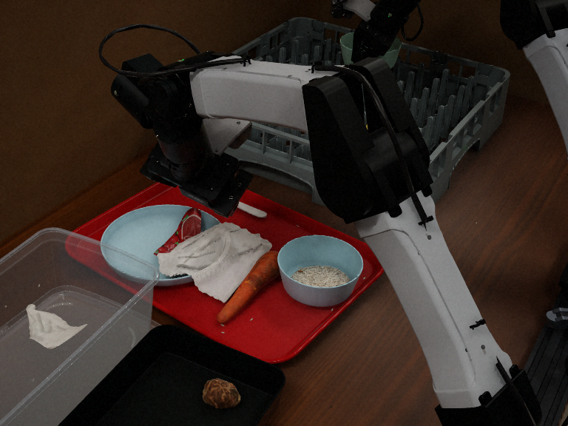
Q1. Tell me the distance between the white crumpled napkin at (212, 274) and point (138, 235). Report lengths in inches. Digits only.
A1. 6.3

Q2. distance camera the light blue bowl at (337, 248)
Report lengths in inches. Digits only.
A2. 44.6

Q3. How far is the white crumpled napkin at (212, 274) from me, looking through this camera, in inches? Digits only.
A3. 43.1

